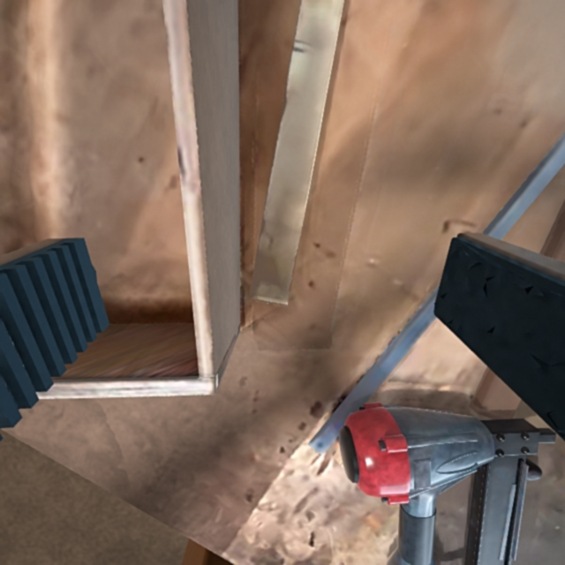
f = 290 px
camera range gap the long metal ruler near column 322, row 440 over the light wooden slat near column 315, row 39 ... 7.4 cm
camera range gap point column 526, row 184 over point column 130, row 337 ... 6.0 cm
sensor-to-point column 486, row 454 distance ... 34.2 cm
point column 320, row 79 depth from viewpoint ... 33.8 cm
